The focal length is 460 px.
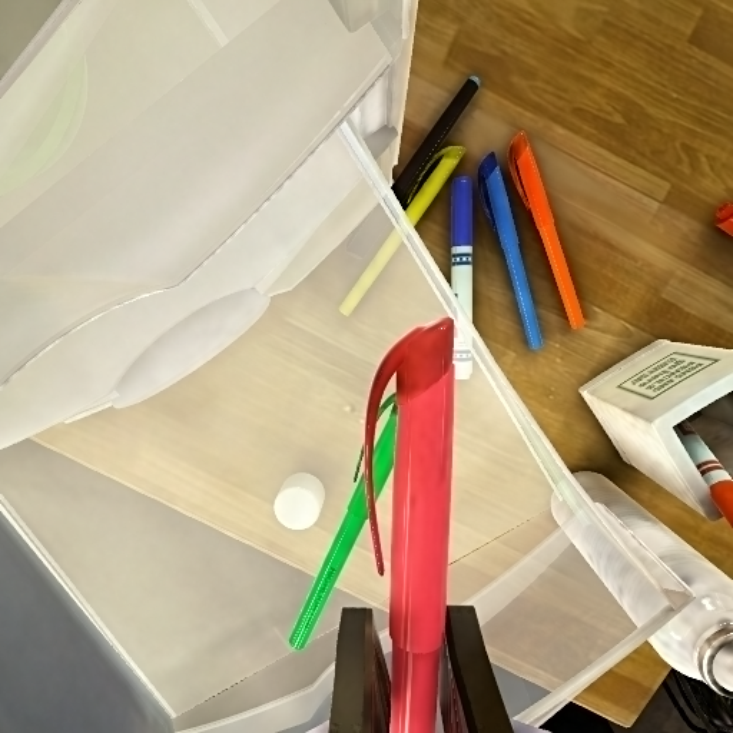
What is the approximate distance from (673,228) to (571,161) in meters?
0.085

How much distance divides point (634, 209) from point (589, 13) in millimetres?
130

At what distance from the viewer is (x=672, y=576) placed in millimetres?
157

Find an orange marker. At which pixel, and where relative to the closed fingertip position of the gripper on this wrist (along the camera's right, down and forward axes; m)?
[569,297], offset (0.130, -0.110, 0.220)

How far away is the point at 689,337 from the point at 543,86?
0.202 metres

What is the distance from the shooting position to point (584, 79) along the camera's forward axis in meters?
0.309

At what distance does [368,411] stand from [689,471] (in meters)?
0.241

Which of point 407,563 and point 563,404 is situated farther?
point 563,404

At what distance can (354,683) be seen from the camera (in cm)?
7.7

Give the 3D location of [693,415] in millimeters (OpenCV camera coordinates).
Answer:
(232, 35, 329)

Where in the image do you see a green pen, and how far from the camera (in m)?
(350, 526), 0.204 m

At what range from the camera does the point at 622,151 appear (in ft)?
1.032

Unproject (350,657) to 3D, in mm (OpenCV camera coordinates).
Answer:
(-3, 52, 83)

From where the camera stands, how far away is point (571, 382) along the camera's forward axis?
1.112 feet

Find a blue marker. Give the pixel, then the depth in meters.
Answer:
(528, 312), 0.323 meters

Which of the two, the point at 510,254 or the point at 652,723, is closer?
the point at 510,254

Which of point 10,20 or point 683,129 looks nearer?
point 10,20

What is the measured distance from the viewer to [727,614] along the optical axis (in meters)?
0.200

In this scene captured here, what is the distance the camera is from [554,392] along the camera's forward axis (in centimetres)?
34.1

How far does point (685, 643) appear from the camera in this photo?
0.204 metres
